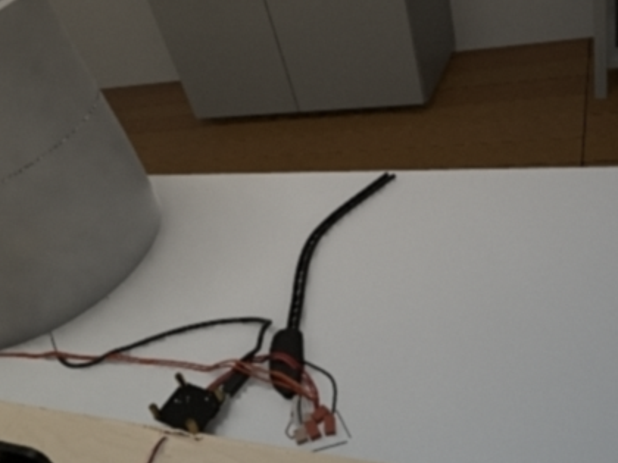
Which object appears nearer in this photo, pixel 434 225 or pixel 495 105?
pixel 434 225

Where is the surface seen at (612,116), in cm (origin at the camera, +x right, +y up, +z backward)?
(83.6, 31.6, -185.0)

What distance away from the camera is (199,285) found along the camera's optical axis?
529 mm

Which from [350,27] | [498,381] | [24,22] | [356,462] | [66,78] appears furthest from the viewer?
[350,27]

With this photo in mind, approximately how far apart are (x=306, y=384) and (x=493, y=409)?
113mm

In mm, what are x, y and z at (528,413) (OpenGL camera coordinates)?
(119, -99, -360)

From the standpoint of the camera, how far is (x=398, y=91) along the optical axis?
211.2 centimetres

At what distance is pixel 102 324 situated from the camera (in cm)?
52.3

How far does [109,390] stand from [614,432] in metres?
0.320

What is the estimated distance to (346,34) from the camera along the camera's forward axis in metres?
2.049

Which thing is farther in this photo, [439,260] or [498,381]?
[439,260]

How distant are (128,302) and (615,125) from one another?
5.390 feet

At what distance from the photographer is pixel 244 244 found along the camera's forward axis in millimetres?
558

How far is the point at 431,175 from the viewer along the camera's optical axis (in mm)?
565

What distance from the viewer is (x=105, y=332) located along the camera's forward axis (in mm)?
513

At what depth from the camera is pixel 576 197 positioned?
49.2cm

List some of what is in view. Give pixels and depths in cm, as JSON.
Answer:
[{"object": "black cable", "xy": [259, 346], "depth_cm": 43.4}, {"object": "power cable", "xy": [306, 260], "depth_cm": 50.9}]

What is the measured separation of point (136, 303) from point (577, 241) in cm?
33.8
